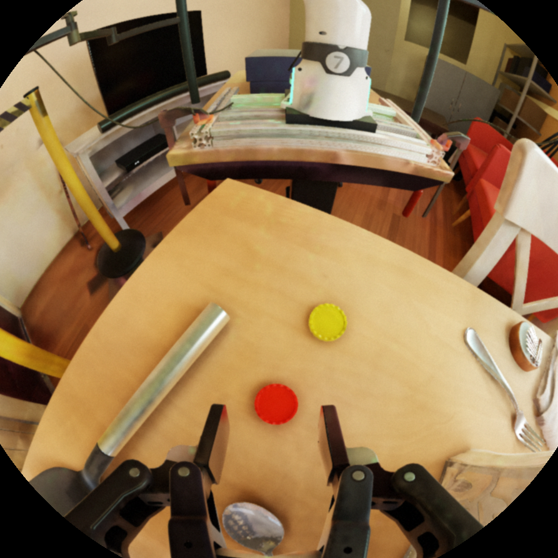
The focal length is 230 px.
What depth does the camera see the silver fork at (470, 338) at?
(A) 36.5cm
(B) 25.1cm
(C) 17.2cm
C
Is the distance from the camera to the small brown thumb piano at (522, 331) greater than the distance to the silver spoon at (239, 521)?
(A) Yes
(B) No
A
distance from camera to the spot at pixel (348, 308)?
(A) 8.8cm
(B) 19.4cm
B
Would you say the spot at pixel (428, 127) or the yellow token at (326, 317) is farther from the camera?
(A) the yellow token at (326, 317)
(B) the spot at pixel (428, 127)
B
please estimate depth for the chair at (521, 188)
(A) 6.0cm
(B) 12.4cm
B
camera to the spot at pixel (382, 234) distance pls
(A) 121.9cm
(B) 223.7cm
A
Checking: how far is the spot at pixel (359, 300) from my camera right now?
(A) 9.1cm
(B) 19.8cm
B
